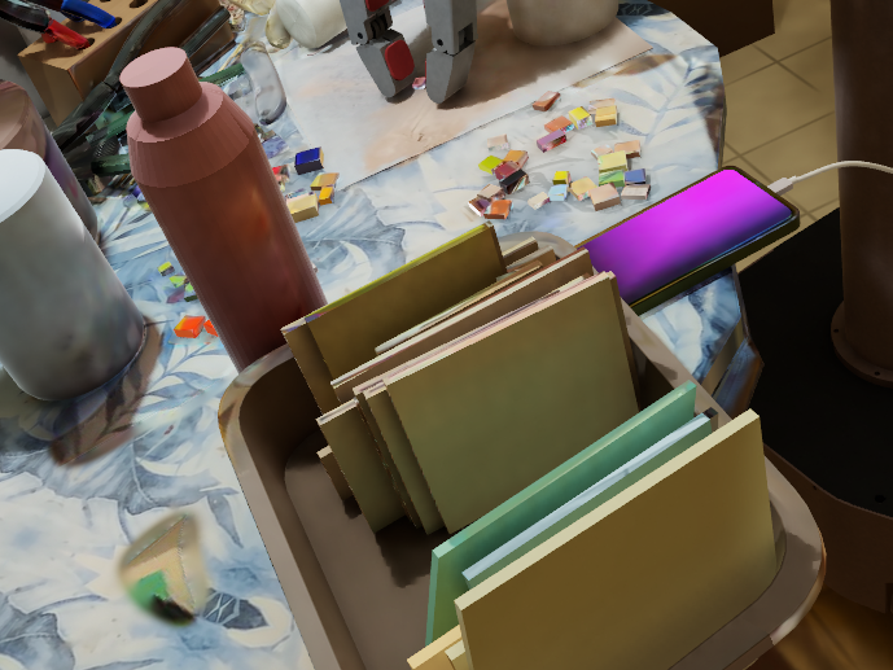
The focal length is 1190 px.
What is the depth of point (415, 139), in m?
1.00
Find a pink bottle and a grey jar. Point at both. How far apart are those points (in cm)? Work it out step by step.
Pink bottle: at (243, 265), depth ≈ 72.5 cm
Grey jar: at (7, 294), depth ≈ 80.5 cm
Gap in the image plane ≈ 17.4 cm
Depth gap = 80.5 − 72.5 = 8.0 cm
Distance = √(gap in the image plane² + depth gap²) = √(17.4² + 8.0²) = 19.2 cm
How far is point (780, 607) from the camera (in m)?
0.54
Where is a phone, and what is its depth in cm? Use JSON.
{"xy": [708, 232], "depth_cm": 81.2}
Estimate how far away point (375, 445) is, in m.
0.66
